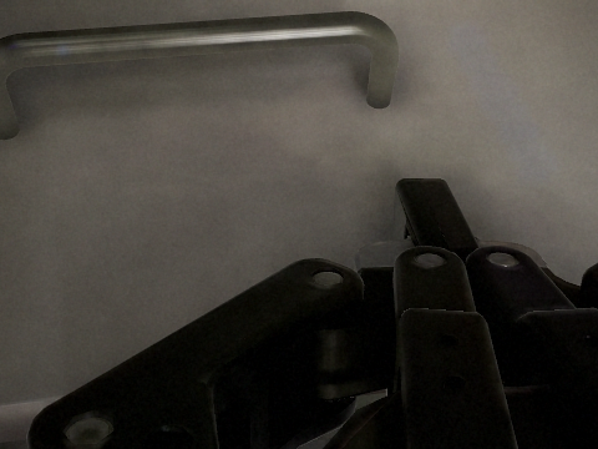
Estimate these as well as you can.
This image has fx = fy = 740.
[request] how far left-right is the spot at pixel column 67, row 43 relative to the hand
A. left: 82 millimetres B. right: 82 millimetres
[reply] A
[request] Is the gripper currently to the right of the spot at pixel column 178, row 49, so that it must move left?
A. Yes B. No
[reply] A
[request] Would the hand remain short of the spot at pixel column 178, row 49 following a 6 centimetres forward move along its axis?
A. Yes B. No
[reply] B
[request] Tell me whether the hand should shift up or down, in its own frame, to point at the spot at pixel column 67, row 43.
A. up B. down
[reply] A
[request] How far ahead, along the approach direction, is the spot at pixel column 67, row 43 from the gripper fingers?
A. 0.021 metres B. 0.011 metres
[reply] A
